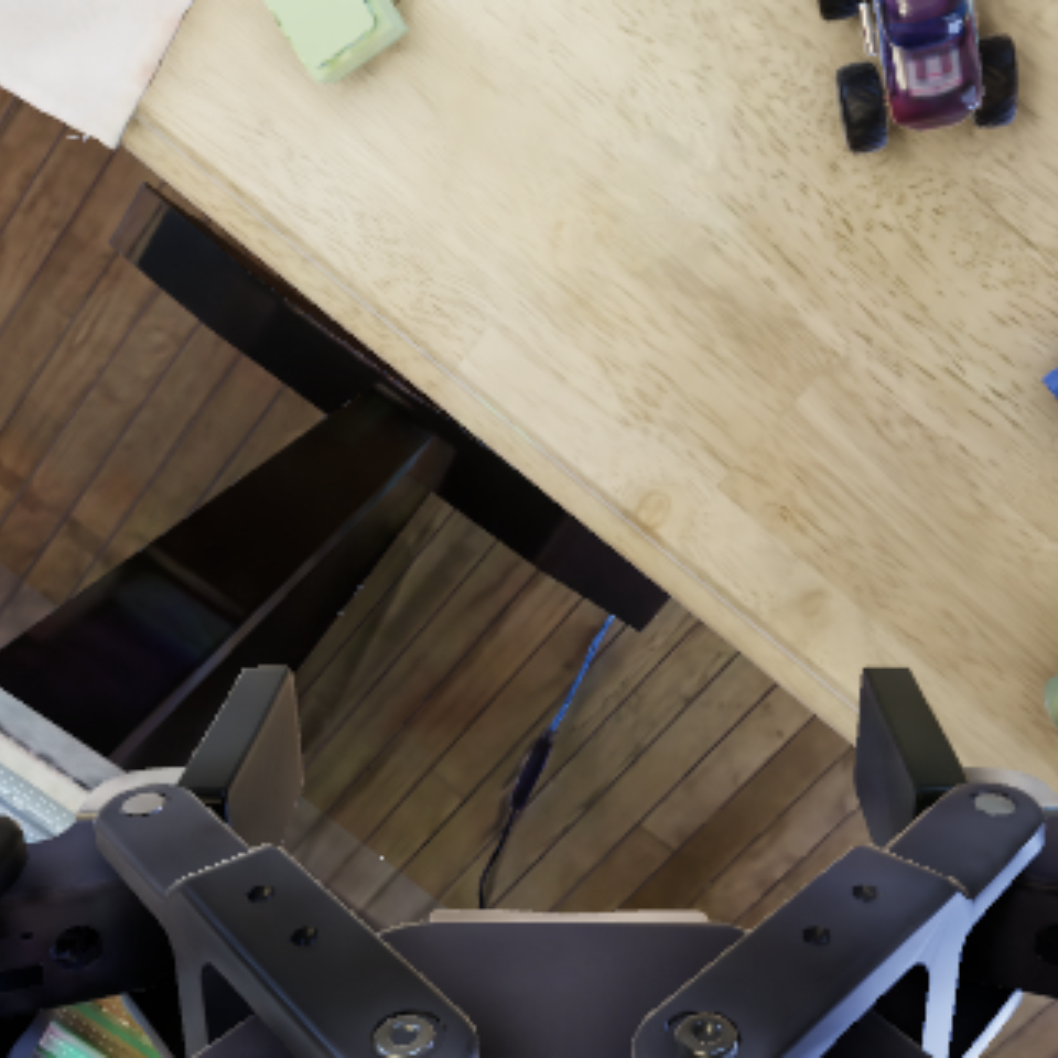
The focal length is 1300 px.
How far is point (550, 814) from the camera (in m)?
1.562
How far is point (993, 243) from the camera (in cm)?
42.8
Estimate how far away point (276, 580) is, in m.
0.892
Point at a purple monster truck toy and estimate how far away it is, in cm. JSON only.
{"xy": [950, 64], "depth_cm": 37.4}
